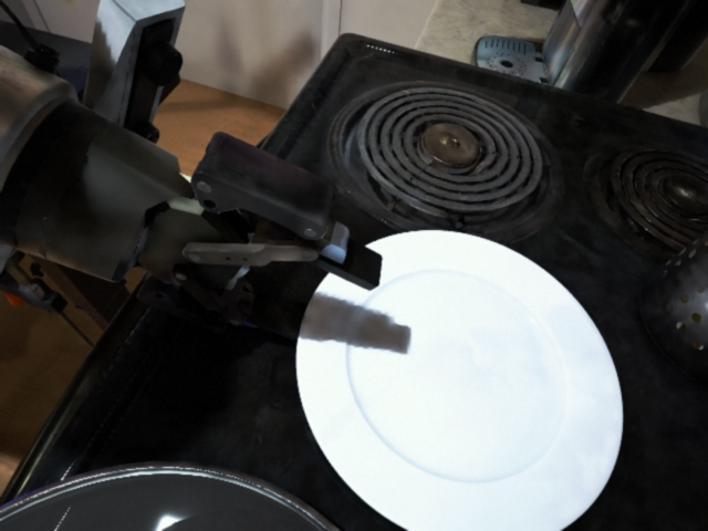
Work out how far the white plate at (502,394) is from point (394,33). [inches]
approximately 56 inches
Work out how far point (191,65) is from point (329,158). [inches]
approximately 70 inches
Work out how far point (159,30) is from point (405,385). [inches]
approximately 10 inches
Work out how far point (426,405) is from point (83,76). [inches]
approximately 27 inches
How far does the camera sit from point (329,158)? [inches]
approximately 16 inches
Please report the distance between the lens and the white plate at (502,394). [inches]
approximately 12 inches
Let me know the depth of point (191,65). [inches]
approximately 73 inches
